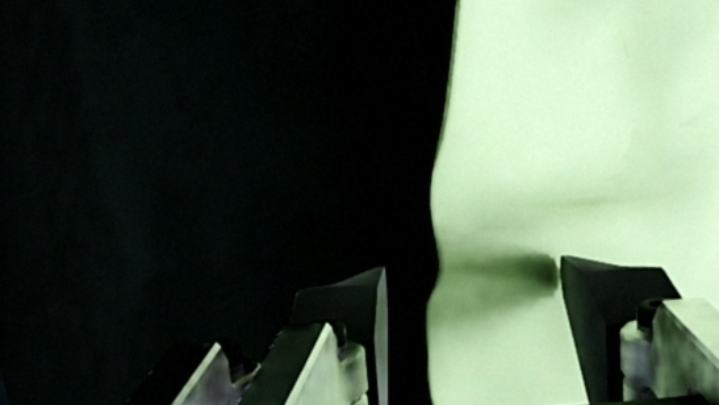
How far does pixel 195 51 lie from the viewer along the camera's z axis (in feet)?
1.484

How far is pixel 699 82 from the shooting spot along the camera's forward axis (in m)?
0.254

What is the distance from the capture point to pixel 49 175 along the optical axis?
677mm

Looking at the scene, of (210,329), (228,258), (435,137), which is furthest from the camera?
(210,329)

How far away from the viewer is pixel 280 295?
1.373 feet

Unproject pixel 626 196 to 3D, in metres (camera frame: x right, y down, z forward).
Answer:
(0.048, -0.001, 0.250)

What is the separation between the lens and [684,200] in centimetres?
25.0

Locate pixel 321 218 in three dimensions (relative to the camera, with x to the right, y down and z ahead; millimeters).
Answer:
(-10, 5, 380)

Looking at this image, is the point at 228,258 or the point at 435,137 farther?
the point at 228,258

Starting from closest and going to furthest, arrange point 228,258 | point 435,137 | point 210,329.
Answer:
1. point 435,137
2. point 228,258
3. point 210,329

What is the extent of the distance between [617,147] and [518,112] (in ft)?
0.068

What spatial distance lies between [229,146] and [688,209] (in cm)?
21.4

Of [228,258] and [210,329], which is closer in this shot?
[228,258]

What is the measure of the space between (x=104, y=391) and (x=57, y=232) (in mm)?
84

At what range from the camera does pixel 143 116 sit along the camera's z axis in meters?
0.517

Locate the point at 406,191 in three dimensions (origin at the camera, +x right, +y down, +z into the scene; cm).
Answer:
(1.1, -0.3, 32.9)

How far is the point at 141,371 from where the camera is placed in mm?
586

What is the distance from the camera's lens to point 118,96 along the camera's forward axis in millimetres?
543

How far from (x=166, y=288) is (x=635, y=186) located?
30.6 cm

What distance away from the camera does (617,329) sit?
7.06 inches
